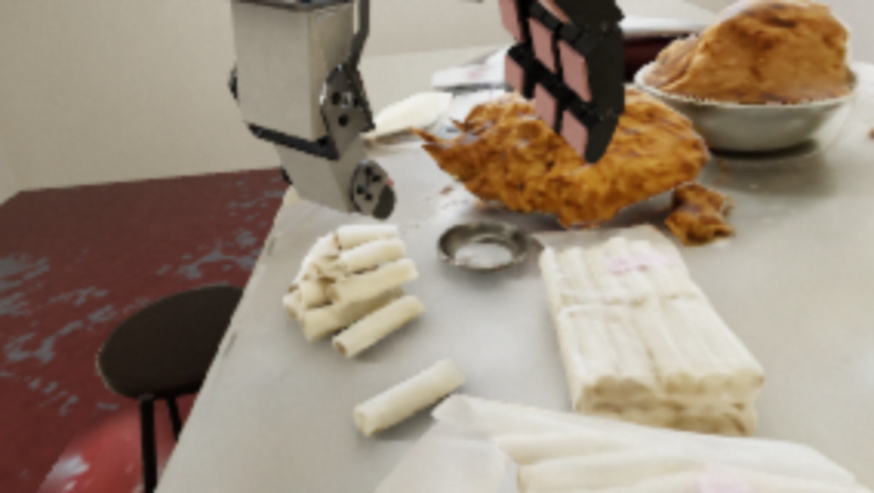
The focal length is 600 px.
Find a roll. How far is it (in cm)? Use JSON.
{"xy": [367, 417], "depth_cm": 36.3}
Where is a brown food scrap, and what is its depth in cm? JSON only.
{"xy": [690, 229], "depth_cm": 54.4}
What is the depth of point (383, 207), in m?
0.270
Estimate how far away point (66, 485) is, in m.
1.415
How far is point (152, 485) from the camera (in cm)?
93.6
